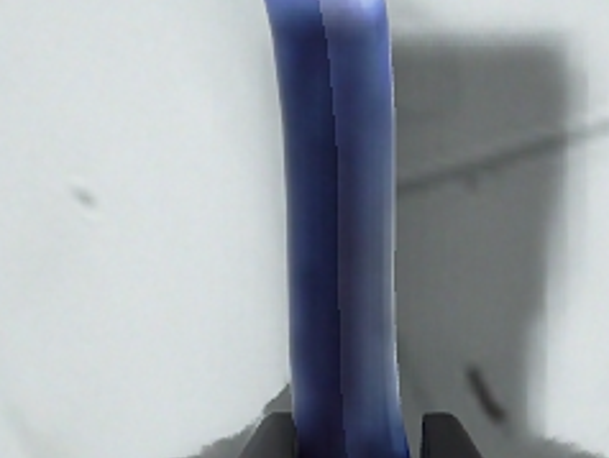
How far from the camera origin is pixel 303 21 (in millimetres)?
80

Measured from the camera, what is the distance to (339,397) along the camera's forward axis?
9.7cm

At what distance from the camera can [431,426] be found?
10.1 cm

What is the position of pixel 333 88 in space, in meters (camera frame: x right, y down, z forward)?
(0.002, -0.011, 0.082)

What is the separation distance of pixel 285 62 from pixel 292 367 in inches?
1.16

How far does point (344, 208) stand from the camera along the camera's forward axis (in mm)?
88

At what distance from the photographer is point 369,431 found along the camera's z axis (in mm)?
99

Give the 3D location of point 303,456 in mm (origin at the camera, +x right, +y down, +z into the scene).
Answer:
(0, 21, 103)

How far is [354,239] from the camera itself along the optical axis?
8.9cm

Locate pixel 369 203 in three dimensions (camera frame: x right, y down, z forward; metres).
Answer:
(0.005, -0.002, 0.088)

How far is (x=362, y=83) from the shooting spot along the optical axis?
0.082 meters

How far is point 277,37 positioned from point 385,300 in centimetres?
2.5

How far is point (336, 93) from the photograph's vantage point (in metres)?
0.082

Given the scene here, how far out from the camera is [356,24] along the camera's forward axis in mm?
80
